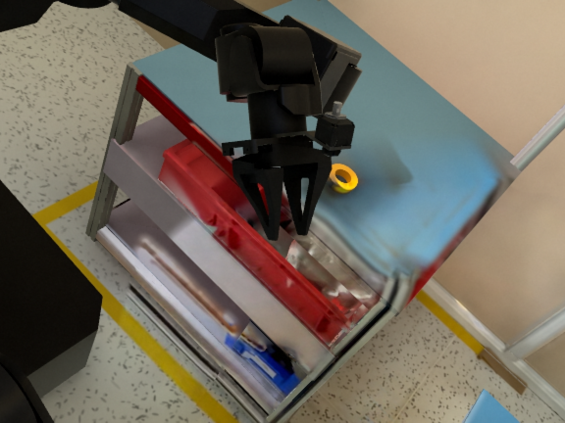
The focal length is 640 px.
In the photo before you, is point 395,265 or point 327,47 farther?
point 395,265

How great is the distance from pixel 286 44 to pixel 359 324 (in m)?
0.845

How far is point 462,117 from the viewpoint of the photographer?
70.11 inches

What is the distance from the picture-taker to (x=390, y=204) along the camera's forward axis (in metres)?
1.452

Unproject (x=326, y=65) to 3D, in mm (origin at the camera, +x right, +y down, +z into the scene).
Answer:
(54, -180, 785)

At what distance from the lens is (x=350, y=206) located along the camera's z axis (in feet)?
4.590

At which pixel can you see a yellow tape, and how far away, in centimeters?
(344,172), 143.6 centimeters

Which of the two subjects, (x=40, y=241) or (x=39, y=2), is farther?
(x=40, y=241)

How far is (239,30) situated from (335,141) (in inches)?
6.35

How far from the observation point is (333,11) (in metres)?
1.866

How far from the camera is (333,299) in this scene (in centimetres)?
140.9

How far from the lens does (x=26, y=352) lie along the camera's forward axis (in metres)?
1.368

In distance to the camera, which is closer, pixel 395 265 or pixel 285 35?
pixel 285 35

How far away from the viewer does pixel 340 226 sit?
4.430ft

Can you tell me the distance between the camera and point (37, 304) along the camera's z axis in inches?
56.73

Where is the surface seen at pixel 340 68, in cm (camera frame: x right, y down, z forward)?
(7.6, -18.7, 83.3)

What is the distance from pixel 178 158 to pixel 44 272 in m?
0.413

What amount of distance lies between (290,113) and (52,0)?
0.398 metres
